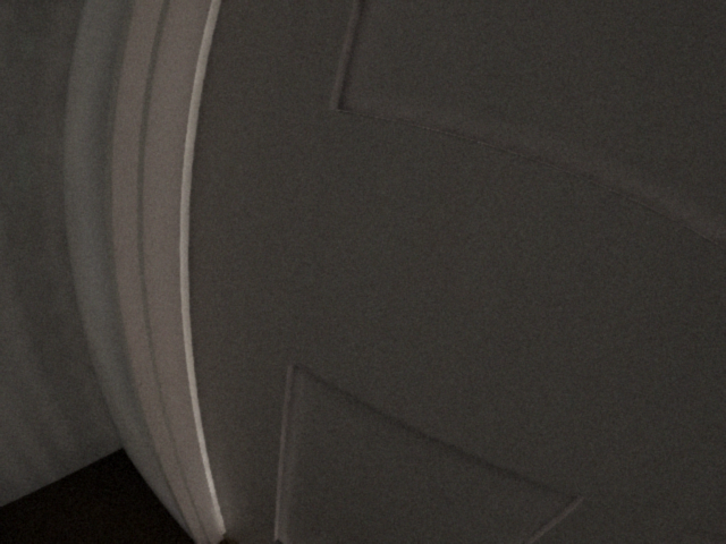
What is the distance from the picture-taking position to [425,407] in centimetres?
18.0

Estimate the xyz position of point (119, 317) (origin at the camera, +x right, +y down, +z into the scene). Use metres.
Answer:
(-0.197, 0.037, 0.226)

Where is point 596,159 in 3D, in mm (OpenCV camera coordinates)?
(98, -48, 115)

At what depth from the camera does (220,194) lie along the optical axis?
21.3cm

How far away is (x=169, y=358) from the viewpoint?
0.26 m

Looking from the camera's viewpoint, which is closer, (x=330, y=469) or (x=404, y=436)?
(x=404, y=436)

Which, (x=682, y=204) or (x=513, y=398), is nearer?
(x=682, y=204)

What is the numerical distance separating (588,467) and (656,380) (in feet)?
0.21

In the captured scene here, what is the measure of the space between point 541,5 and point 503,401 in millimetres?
193

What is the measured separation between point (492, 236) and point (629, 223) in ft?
0.20

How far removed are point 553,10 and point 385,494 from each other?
0.33 m

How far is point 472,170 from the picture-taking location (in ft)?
0.45

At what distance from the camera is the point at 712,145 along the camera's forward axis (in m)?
0.08

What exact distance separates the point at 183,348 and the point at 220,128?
0.19m

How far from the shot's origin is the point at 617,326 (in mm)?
121

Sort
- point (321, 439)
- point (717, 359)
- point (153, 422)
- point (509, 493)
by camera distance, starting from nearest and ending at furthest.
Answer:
point (717, 359) < point (509, 493) < point (321, 439) < point (153, 422)

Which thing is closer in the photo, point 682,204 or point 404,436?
point 682,204

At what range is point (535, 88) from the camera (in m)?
0.12

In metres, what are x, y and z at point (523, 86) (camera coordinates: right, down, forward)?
(0.069, -0.080, 0.121)

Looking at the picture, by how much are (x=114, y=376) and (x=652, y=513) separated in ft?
1.76

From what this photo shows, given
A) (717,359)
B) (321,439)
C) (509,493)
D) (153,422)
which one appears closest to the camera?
(717,359)

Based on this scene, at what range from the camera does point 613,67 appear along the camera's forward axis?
98 mm

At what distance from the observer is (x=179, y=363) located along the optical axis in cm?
27.5
